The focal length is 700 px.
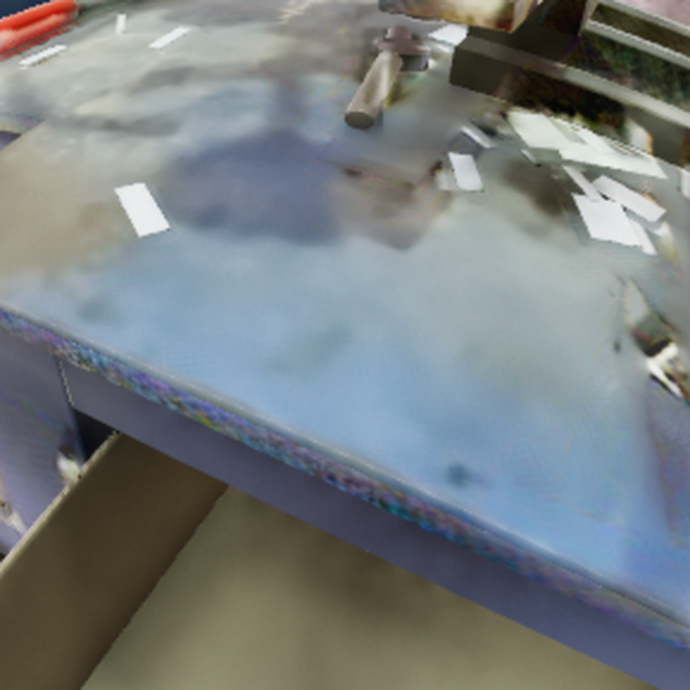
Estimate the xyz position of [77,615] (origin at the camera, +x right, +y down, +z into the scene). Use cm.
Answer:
(-7.2, 7.2, 16.8)

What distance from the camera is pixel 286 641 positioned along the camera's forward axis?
20.5 cm

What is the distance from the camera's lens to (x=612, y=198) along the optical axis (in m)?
0.165

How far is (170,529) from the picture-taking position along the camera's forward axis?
21.0cm

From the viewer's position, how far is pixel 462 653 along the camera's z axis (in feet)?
0.685

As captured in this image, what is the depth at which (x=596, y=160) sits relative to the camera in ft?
0.589

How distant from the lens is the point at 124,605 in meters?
0.196

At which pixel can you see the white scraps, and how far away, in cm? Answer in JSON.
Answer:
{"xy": [610, 227], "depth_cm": 15.5}

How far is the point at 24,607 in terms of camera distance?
0.142m

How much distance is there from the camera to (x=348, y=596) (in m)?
0.219
